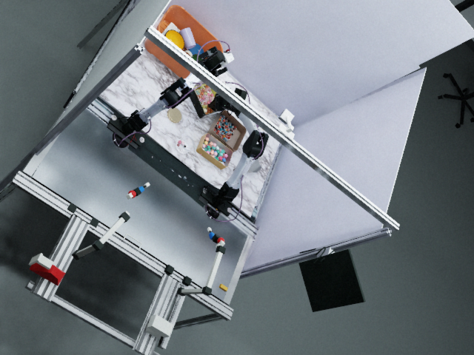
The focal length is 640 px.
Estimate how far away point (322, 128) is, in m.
3.678
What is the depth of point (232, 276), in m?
3.282
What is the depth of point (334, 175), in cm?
247.7
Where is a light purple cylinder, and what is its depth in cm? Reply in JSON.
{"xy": [187, 44], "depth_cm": 342.9}
